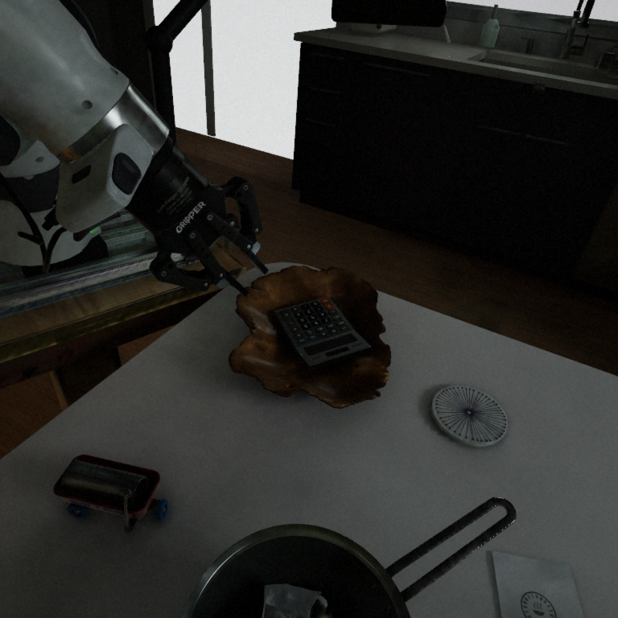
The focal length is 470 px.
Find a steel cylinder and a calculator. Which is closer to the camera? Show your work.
Steel cylinder: at (104, 478), depth ≈ 48.2 cm
Calculator: at (332, 339), depth ≈ 71.0 cm
Compare the depths: 48.2 < 71.0
Answer: steel cylinder
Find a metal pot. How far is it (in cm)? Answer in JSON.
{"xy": [247, 579], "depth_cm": 42.1}
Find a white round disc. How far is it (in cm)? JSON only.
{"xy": [477, 423], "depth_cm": 63.4}
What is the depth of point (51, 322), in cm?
72.7
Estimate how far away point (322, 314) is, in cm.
74.9
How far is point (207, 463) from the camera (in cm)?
56.7
